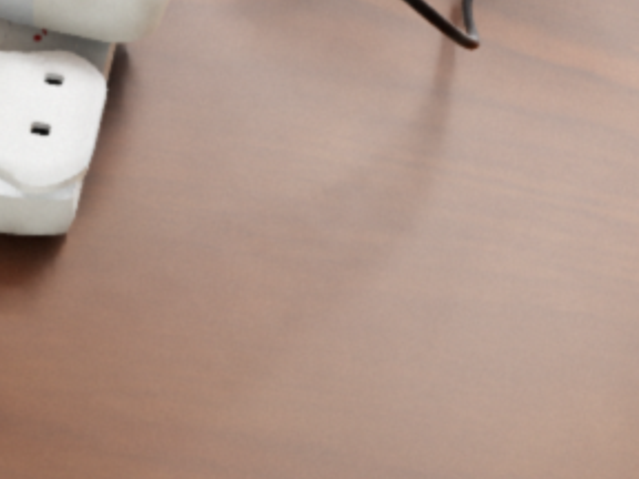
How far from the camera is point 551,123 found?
0.380 meters

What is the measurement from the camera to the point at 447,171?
35.8 cm

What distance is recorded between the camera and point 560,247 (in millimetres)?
354

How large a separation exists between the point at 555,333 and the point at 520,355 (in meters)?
0.017

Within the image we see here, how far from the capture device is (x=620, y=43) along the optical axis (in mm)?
410

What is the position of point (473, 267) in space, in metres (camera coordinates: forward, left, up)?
(0.342, -0.053, -0.009)

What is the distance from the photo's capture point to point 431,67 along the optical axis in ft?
1.245

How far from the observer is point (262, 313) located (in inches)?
12.47

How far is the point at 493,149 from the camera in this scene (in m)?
0.368

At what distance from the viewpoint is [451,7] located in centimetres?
39.7

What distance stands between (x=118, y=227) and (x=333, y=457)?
0.097 m

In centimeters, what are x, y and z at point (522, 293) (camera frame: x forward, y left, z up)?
(34.2, -7.0, -1.9)

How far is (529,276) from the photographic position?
1.134 ft

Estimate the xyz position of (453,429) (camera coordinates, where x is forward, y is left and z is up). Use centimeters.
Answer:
(31.3, -4.2, -5.9)
